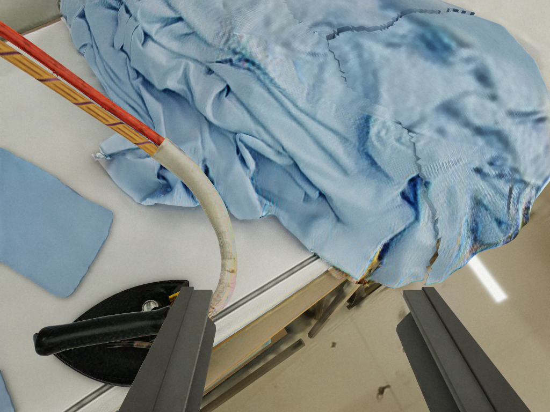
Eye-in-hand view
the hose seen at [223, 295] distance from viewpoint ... 44.3 cm
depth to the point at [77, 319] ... 51.5 cm
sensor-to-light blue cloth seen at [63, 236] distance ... 57.2 cm
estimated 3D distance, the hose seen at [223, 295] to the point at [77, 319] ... 23.8 cm
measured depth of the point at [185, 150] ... 55.2 cm
